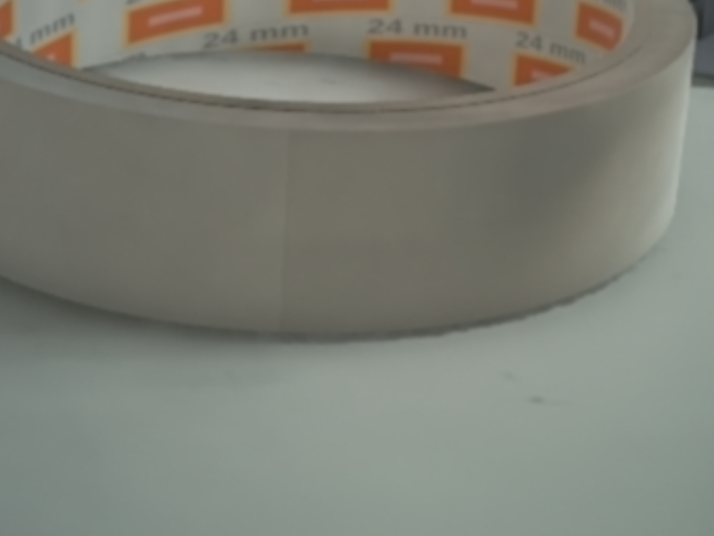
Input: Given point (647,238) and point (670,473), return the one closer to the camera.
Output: Point (670,473)
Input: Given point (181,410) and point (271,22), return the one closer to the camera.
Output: Point (181,410)
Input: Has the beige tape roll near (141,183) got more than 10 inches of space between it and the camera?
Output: Nope
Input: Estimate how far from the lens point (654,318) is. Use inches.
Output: 8.6 inches
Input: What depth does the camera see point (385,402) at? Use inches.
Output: 7.8 inches
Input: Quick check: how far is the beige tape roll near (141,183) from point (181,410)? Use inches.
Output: 0.9 inches
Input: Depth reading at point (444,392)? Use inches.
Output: 7.9 inches
